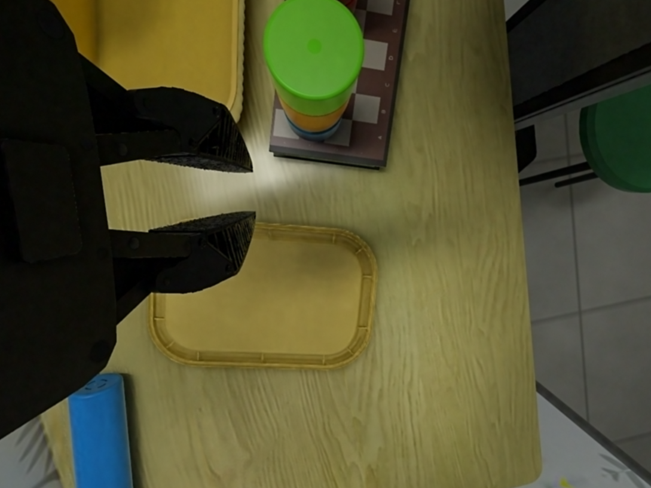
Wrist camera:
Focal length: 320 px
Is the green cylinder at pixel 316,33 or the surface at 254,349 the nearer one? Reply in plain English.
the green cylinder at pixel 316,33
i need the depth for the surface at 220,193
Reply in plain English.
Roughly 0.362 m.
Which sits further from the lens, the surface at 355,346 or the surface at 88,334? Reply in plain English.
The more distant is the surface at 355,346.
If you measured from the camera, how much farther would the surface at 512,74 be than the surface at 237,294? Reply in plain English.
0.084 m behind.
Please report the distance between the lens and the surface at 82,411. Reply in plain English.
Looks like 0.341 m.
